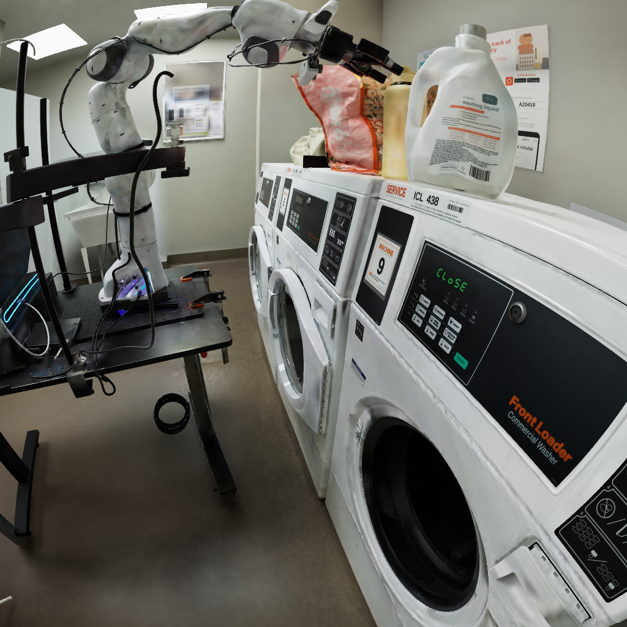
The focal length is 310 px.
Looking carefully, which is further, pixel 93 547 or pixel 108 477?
pixel 108 477

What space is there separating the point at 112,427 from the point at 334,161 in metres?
1.560

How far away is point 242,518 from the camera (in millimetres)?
991

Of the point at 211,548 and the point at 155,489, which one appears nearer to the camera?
the point at 211,548

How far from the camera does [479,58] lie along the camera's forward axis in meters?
0.311

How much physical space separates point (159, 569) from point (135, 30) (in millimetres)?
1599

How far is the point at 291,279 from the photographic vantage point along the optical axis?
3.077 feet

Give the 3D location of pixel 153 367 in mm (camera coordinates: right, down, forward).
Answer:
(-989, 335, 1745)

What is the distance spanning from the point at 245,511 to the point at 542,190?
1637 millimetres

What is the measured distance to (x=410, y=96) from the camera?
0.421m

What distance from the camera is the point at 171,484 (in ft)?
3.551

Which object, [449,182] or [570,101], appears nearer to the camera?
[449,182]

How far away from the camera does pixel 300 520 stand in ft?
3.297

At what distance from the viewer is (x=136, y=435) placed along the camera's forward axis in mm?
1282

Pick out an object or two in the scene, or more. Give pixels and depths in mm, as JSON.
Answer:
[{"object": "washing machine detergent drawer", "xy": [523, 582], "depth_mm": 188}, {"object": "washing machine door", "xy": [297, 343], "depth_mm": 1255}, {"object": "laundry detergent jug", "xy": [441, 150], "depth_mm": 402}]

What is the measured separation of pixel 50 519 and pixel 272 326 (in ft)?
4.378

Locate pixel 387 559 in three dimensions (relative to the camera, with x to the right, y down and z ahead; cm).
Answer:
(18.2, 60.8, 59.2)

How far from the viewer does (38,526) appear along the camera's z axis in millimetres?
727
